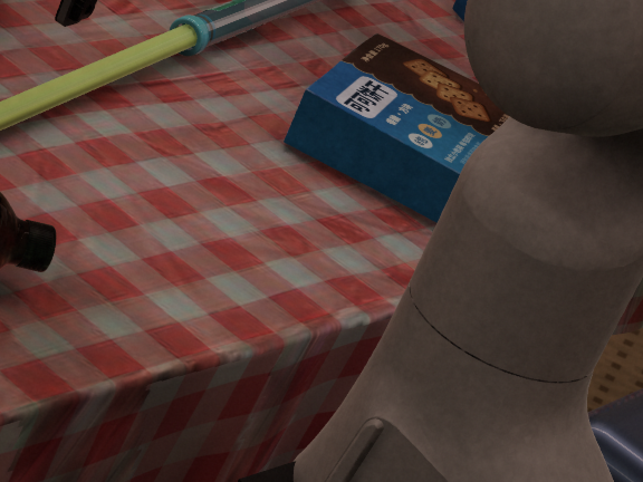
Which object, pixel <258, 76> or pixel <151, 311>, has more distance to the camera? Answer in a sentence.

Of pixel <258, 76> and pixel <151, 311>, the camera is farther from pixel <258, 76>.

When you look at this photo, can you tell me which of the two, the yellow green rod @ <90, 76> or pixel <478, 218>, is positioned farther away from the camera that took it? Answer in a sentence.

Given the yellow green rod @ <90, 76> and pixel <478, 218>, the farther one from the lens is the yellow green rod @ <90, 76>.

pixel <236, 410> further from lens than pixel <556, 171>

Yes.

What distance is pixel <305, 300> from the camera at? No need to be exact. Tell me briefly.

Pixel <305, 300> sits 1.5 metres from the camera.

